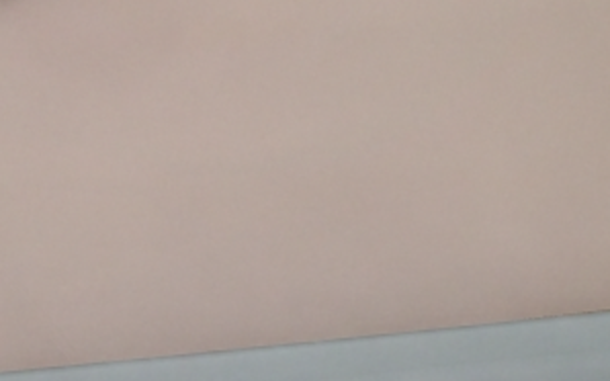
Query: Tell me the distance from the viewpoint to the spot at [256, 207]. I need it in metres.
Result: approximately 0.475 metres
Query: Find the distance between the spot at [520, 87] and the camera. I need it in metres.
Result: approximately 0.498 metres
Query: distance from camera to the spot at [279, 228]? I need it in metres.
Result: approximately 0.475 metres
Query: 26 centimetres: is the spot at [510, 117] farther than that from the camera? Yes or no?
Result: yes
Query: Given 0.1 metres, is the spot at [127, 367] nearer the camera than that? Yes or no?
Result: no
